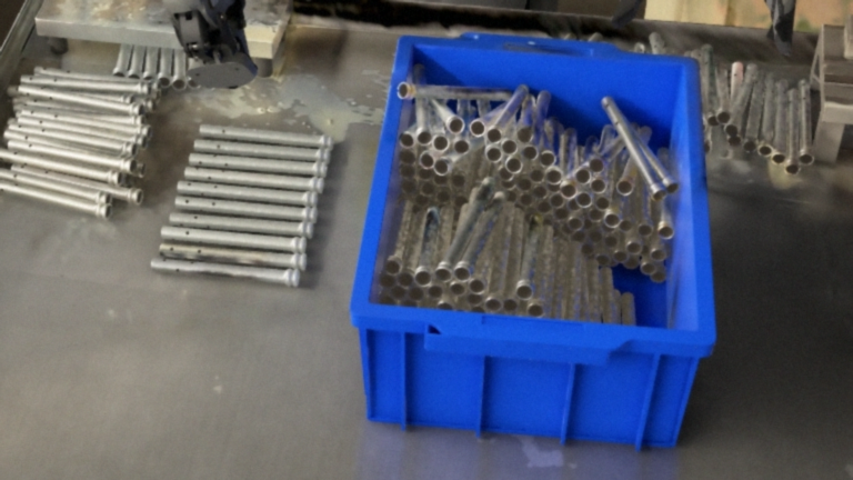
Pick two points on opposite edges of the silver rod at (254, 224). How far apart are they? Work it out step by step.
Real size ≈ 12.9 cm
Opposite edges: (170, 216), (313, 230)
Size in the image = √((313 - 170)² + (230 - 216)²) = 144 px
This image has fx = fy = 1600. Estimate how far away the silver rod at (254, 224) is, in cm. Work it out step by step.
Depth = focal length × real size / size in the image = 1600 × 12.9 / 144 = 143.3 cm
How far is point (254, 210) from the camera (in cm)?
143.7
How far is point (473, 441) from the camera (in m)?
1.254
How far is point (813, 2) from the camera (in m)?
2.480
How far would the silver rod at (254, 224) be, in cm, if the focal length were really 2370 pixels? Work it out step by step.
Depth = focal length × real size / size in the image = 2370 × 12.9 / 144 = 212.3 cm
